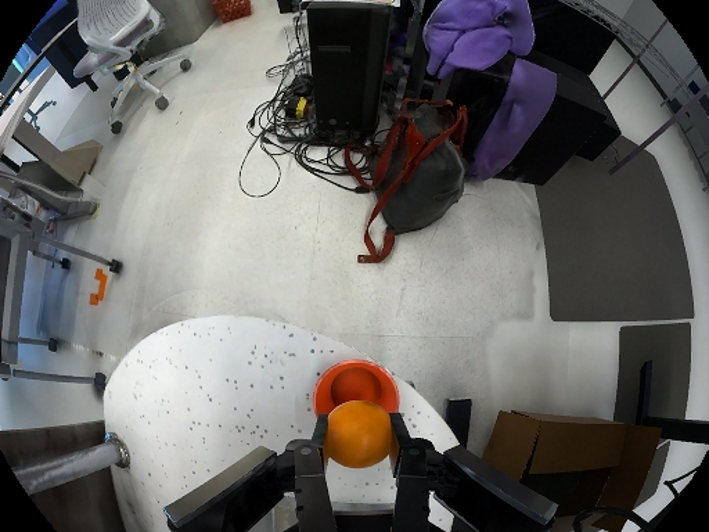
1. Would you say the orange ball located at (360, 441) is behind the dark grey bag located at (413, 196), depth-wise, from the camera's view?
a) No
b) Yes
a
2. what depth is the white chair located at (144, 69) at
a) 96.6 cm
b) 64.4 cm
a
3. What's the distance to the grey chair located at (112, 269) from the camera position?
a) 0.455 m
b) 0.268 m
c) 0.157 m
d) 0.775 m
d
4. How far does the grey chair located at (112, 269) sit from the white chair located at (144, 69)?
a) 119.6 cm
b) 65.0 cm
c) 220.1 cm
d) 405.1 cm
a
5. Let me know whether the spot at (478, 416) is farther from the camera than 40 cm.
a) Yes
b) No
a
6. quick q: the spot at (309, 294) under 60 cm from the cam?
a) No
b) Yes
a
